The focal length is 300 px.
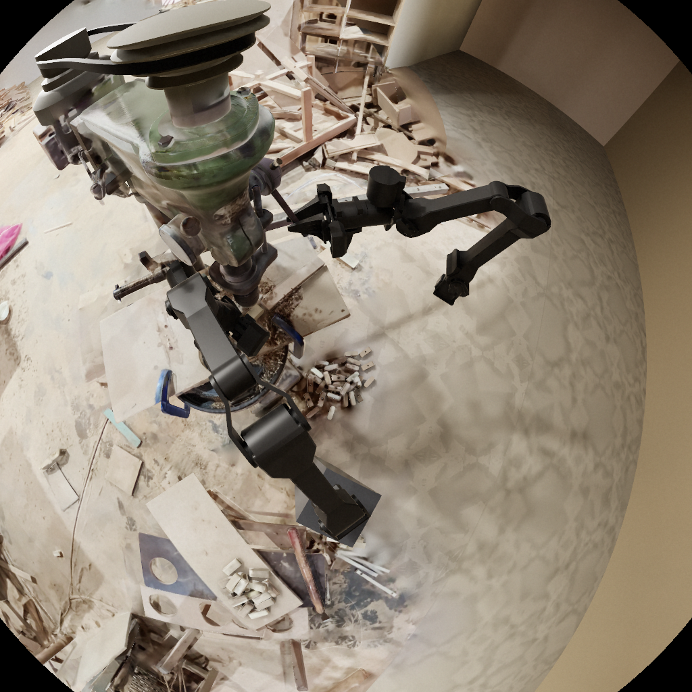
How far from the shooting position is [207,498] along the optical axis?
2.424ft

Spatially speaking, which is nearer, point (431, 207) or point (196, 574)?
point (431, 207)

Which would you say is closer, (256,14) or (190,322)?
(256,14)

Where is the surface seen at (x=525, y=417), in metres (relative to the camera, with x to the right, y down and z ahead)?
(1.039, 0.417, 1.512)

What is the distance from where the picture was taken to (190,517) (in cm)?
70.9

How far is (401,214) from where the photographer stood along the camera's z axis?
1.714ft

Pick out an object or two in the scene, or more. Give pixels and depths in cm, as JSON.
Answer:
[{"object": "light board", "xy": [189, 532], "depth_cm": 69.4}, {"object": "drill press lever", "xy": [268, 171], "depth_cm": 40.7}, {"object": "green drill press", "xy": [199, 175], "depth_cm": 21.4}, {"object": "blue board", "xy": [190, 588], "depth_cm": 64.3}]

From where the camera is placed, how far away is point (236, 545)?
0.710 meters

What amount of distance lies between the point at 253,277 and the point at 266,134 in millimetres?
292

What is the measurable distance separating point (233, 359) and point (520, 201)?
1.839ft

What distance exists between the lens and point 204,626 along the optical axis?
608 millimetres

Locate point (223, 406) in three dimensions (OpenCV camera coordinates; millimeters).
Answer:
(-279, 137, 642)

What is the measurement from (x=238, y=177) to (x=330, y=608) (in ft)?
5.284

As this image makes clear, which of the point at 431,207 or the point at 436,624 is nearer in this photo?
the point at 431,207

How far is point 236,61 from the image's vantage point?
0.159 meters

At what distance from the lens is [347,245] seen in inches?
23.95

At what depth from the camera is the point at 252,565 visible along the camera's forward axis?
698 mm

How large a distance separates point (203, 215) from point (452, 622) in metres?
1.978
